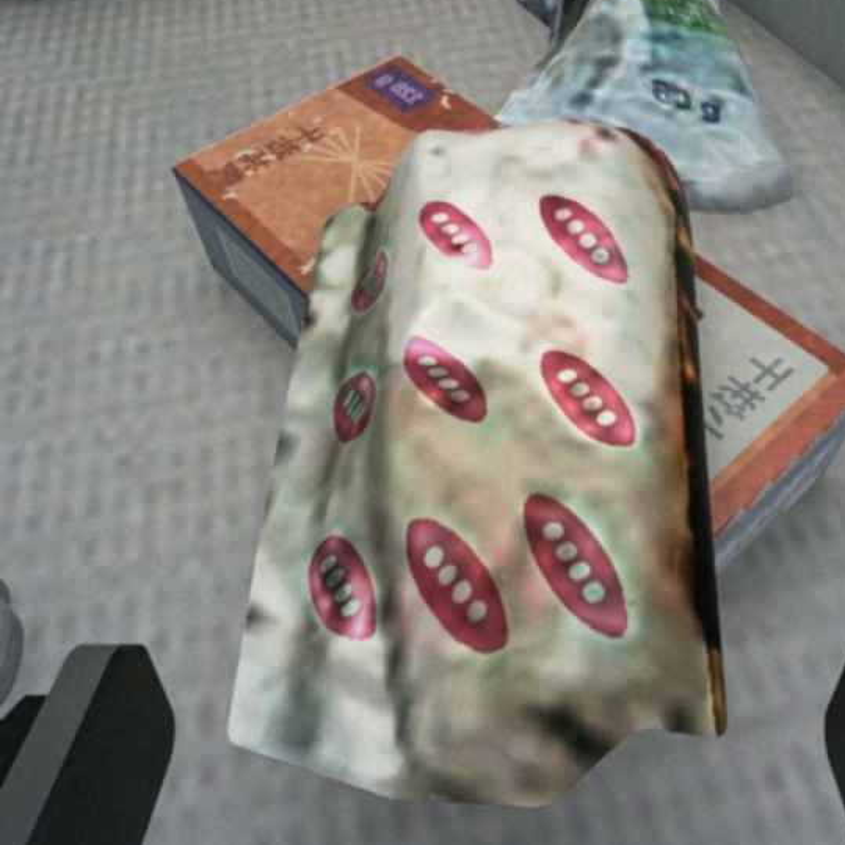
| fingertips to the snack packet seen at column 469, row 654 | 1.8 in |
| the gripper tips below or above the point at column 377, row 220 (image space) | below |
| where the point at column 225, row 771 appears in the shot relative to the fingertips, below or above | below |
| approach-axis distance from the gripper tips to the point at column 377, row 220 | 5.5 in |
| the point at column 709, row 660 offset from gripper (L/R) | right 1.5 in |
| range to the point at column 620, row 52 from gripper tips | 10.9 in |
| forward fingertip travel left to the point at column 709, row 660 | 0.9 in |
